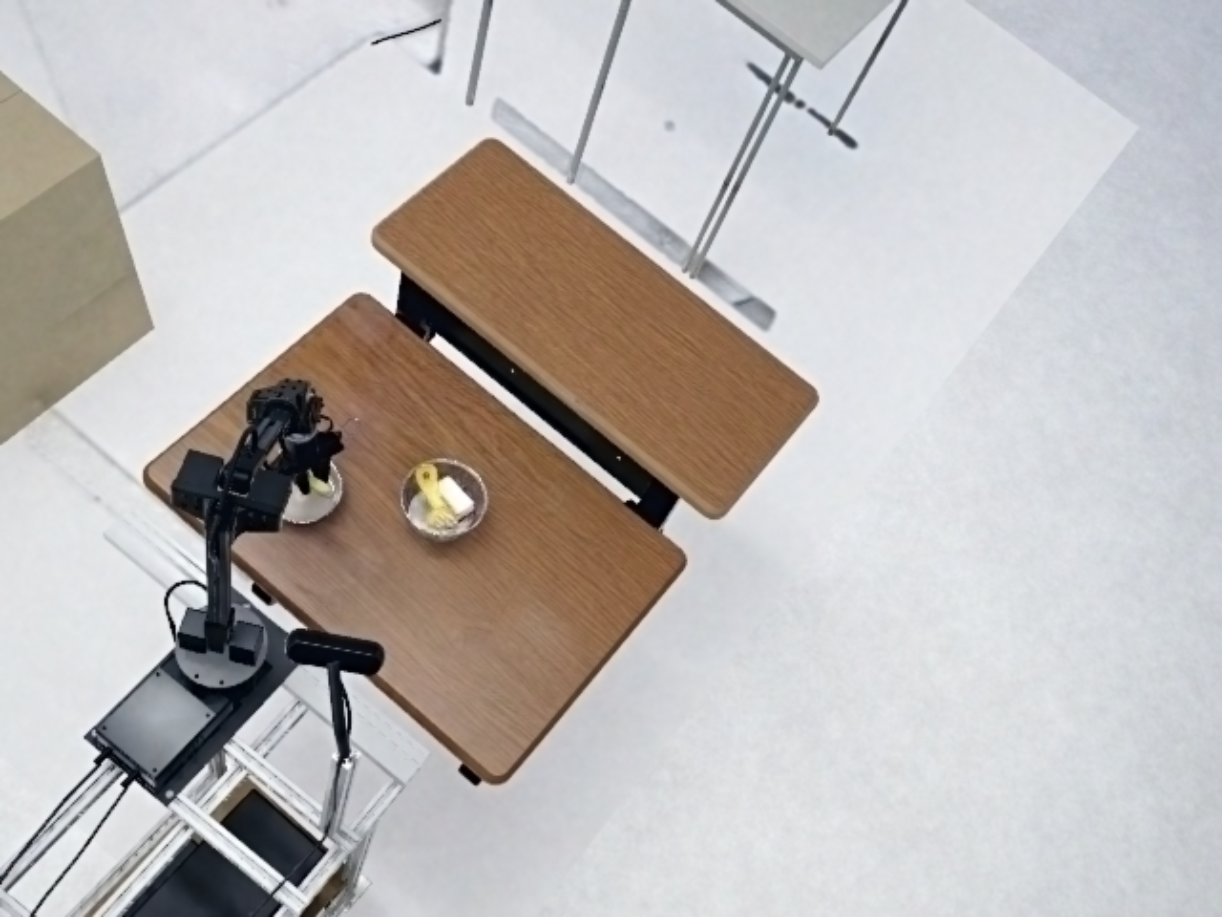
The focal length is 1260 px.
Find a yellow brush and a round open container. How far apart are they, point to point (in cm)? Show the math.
Yellow brush: pixel (449, 518), depth: about 164.5 cm
Round open container: pixel (415, 497), depth: about 167.0 cm
Difference across the image: about 5.6 cm
Depth difference = 167.0 - 164.5 = 2.5 cm
Straight-line distance = sqrt(difference across the image^2 + depth difference^2) = sqrt(5.6^2 + 2.5^2) = 6.1 cm
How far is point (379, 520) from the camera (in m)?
1.647
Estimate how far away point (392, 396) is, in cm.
173.3
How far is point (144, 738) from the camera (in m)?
1.383
